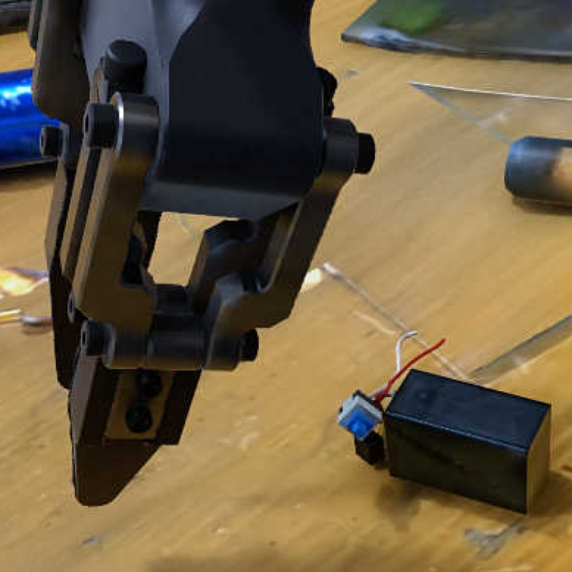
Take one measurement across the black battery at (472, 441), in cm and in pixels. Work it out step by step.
Physical size: about 4.8 cm
Edges: (383, 386), (540, 484)
Size in the image = sqrt((540 - 383)^2 + (484 - 386)^2) = 185 px
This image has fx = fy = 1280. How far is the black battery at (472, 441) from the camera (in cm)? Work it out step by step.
Distance from the camera = focal length * physical size / size in the image = 1280 * 4.8 / 185 = 33.2 cm
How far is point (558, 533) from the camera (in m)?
0.324
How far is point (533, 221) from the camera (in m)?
0.416
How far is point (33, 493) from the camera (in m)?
0.345
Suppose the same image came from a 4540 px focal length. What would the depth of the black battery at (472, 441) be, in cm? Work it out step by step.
Distance from the camera = focal length * physical size / size in the image = 4540 * 4.8 / 185 = 117.8 cm
